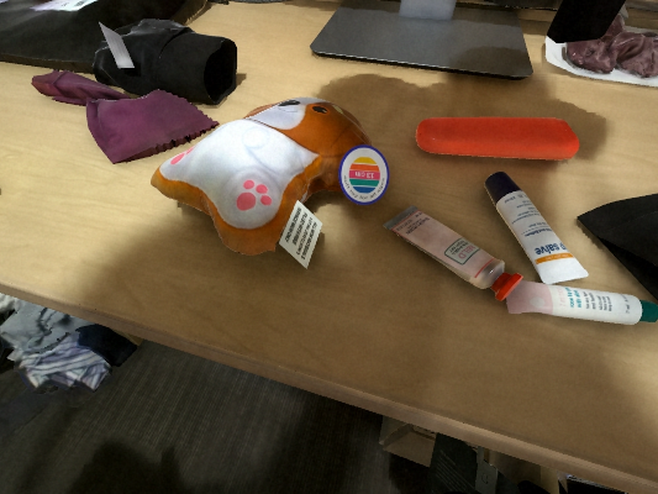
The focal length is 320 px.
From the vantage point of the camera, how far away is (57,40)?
13.50 inches

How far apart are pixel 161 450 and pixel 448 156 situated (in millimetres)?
915

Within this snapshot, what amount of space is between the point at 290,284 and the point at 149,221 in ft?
0.36

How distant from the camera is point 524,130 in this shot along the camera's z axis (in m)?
0.26

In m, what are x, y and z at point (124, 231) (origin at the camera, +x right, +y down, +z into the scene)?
(-0.137, -0.010, 0.205)

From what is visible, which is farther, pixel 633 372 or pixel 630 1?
pixel 630 1

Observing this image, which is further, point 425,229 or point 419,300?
point 425,229

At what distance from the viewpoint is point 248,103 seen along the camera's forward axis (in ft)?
1.01

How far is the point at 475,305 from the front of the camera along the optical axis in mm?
182

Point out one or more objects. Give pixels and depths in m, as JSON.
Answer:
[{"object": "red elongated case", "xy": [464, 140], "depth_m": 0.253}, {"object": "black folded cloth", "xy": [149, 67], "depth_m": 0.276}, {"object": "monitor", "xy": [380, 38], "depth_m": 0.395}, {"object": "purple cloth", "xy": [108, 113], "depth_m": 0.257}]

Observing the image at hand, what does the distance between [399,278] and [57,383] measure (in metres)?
1.03

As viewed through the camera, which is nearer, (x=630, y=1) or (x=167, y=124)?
(x=167, y=124)

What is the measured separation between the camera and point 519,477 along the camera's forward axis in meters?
0.27

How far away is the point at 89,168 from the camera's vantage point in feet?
0.80

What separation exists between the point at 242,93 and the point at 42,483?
995mm

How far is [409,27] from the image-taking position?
0.42m

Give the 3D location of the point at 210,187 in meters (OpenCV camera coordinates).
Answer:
(-0.063, -0.031, 0.163)

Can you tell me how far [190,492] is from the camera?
0.71m
